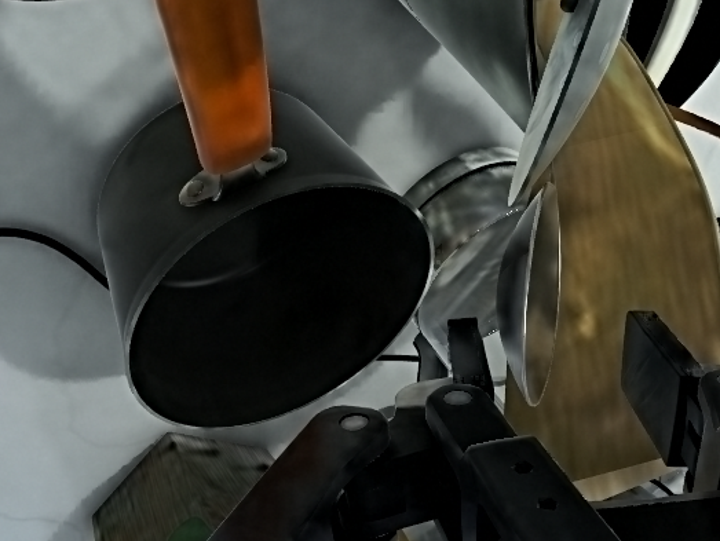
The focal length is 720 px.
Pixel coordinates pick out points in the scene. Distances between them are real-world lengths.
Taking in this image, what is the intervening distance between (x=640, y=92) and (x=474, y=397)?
0.184 m

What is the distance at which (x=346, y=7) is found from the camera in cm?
38.5

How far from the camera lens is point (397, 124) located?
1.533 feet

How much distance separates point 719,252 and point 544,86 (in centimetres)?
11.1

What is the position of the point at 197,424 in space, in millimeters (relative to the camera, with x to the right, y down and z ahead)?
(-92, 84, 393)

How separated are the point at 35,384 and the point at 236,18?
1.166 feet

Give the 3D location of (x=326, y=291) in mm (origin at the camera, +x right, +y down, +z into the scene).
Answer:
(-21, 13, 461)

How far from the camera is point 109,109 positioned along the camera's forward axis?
0.358 metres

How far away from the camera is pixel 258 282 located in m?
0.481

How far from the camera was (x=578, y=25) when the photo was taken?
0.166 m

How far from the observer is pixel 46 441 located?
50.7 centimetres

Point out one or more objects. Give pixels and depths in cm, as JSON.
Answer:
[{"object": "metal ladle", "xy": [530, 252], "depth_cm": 19.2}, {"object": "small pot", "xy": [262, 223], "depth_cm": 46.7}, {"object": "silver utensil", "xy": [609, 6], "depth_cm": 10.0}]

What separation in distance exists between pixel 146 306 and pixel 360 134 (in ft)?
0.556

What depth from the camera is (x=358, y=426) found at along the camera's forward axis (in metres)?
0.120

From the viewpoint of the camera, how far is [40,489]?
1.777 ft
